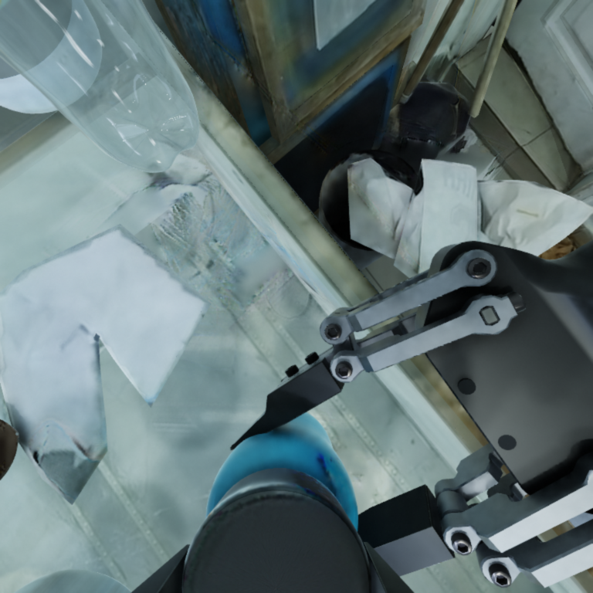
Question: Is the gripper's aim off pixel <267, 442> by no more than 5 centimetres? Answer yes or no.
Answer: Yes.

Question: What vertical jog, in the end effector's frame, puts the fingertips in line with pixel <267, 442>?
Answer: 2.7 centimetres up.

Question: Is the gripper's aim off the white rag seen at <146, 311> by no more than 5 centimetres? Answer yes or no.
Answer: No.

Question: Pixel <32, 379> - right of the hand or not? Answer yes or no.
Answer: No.

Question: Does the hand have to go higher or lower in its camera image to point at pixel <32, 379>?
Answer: Up.

